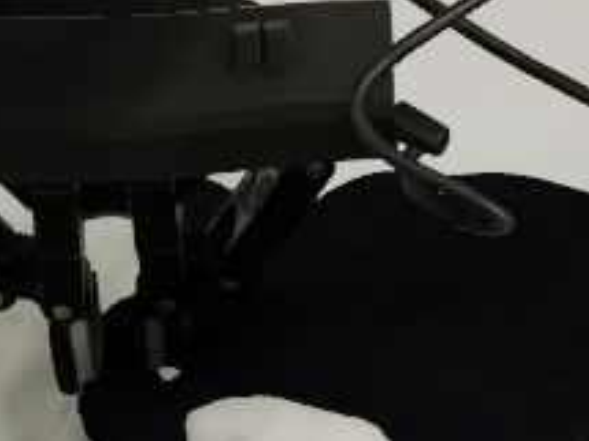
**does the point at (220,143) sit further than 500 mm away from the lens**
Yes.

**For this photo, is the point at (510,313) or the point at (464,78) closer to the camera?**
The point at (510,313).

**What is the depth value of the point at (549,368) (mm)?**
~815 mm.

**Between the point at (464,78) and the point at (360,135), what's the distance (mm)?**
~365 mm.

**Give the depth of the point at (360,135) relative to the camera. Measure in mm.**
~689 mm.

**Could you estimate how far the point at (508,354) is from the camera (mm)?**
~820 mm.

